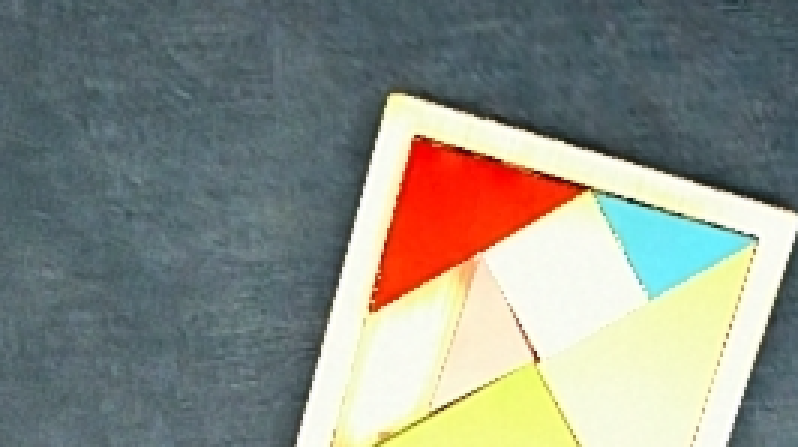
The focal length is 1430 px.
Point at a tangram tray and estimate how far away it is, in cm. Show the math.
Position in the image: (367, 394)
Opposite edges: (336, 294), (734, 414)
Span in pixels = √((734 - 336)² + (414 - 294)²) = 416 px
Actual span ≈ 11.5 cm
Distance = focal length · actual span / span in pixels = 1430 · 11.5 / 416 = 39.5 cm
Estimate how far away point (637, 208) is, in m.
0.387
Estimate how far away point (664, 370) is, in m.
0.397
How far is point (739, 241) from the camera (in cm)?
38.9
